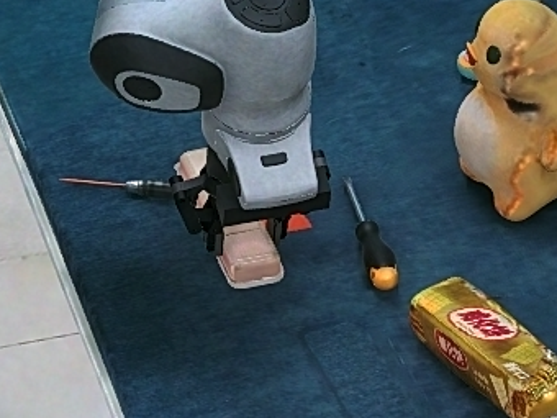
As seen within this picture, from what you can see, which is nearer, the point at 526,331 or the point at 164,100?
the point at 164,100

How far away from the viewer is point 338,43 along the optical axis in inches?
162.65

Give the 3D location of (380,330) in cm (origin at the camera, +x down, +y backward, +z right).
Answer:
(10.9, -372.9, 9.2)

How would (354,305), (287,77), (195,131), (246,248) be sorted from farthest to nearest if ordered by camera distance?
1. (195,131)
2. (354,305)
3. (246,248)
4. (287,77)

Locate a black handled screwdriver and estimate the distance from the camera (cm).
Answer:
(374,253), 378.0 cm

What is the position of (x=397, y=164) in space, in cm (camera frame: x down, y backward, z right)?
(-4.2, -394.8, 11.3)

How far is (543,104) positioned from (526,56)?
2.00 inches

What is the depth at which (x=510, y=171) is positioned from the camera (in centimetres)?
381.8

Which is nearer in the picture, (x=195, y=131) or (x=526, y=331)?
(x=526, y=331)

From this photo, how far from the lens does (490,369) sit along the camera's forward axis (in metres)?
3.605

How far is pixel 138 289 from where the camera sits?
3.798 metres

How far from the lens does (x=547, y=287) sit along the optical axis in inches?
148.50

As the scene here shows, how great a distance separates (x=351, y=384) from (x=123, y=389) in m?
0.202

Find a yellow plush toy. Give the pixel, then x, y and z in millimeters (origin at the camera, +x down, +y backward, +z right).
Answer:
(538,143), at (-60, -3810, 239)

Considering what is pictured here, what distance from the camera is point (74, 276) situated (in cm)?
383.1

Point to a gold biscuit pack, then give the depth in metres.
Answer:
[462,331], 3.640 metres

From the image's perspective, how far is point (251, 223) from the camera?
11.672 feet

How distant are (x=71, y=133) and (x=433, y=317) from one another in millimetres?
516

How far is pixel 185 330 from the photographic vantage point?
3742 mm

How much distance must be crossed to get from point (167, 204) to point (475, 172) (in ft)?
0.967
